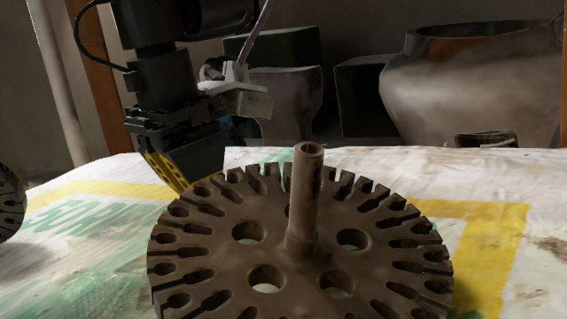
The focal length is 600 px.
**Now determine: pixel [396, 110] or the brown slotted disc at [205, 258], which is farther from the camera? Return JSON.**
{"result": "pixel [396, 110]"}

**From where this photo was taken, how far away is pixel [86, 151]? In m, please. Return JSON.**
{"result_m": 1.342}

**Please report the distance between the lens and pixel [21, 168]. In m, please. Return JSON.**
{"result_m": 1.932}

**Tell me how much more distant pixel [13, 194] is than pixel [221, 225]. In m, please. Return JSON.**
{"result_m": 0.144}

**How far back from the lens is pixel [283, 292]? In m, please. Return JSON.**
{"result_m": 0.312}

